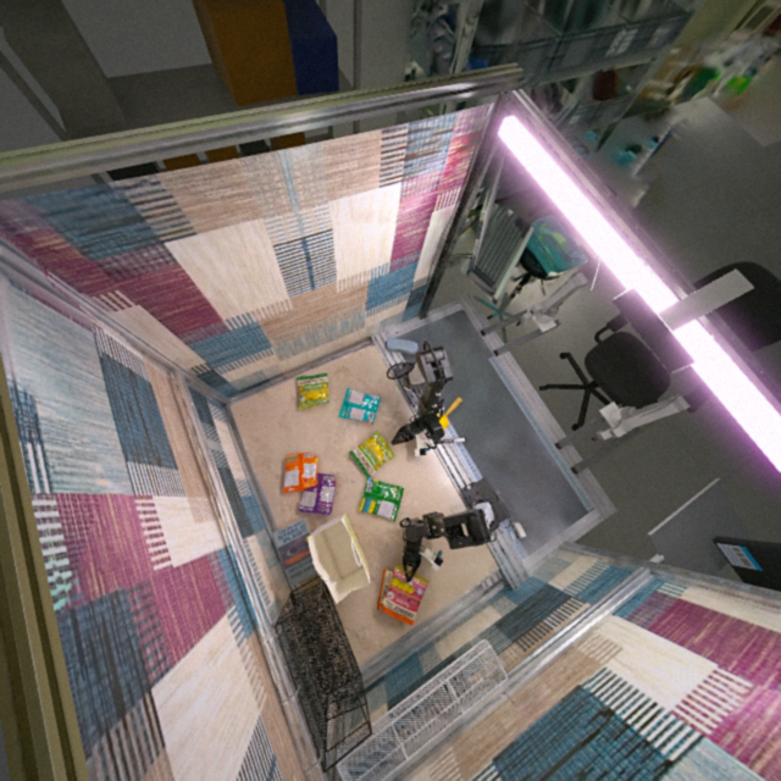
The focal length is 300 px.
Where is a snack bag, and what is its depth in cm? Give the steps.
Position in the image: (397, 594)
Opposite edges: (388, 588), (420, 602)
Apparent size = sqrt((420 - 388)^2 + (602 - 588)^2) = 35 px
Physical size ≈ 12.7 cm
Distance from the camera = focal length * physical size / apparent size = 300 * 12.7 / 35 = 108.9 cm
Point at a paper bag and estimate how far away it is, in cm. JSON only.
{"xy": [343, 566], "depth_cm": 114.5}
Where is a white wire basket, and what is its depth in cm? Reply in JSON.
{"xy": [399, 716], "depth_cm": 72.7}
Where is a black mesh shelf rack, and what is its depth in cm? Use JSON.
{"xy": [315, 716], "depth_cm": 74.8}
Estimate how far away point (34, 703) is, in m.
0.27
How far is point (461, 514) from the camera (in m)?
0.91
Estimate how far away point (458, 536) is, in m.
0.92
